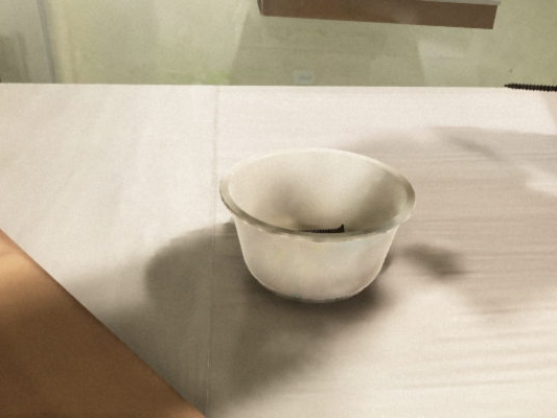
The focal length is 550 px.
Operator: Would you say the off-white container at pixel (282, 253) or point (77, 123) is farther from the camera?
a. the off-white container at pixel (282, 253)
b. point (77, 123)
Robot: b.
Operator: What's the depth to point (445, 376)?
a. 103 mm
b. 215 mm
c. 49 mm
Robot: b.
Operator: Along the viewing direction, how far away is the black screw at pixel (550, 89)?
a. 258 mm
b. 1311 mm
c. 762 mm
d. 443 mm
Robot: a.
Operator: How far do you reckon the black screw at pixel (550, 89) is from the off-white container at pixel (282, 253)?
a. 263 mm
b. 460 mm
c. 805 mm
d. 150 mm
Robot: d.
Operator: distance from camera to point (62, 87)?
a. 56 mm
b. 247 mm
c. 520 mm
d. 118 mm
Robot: c.
